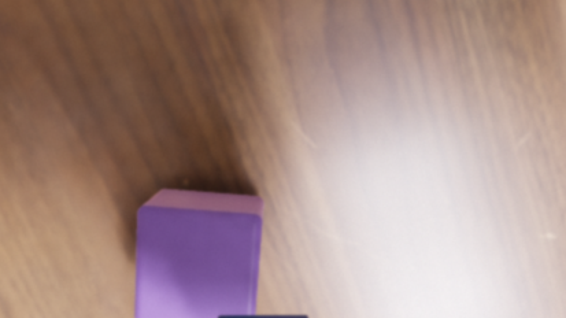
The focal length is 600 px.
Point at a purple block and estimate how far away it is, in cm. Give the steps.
Pixel: (199, 240)
Edge pixels: (135, 255), (258, 264)
Size in pixels = √((258 − 135)² + (264 − 255)²) = 123 px
True size ≈ 4.1 cm
Distance from the camera = focal length × true size / size in pixels = 600 × 4.1 / 123 = 20.0 cm
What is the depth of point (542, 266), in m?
0.241
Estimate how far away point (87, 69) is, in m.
0.224
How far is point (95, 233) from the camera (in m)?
0.239
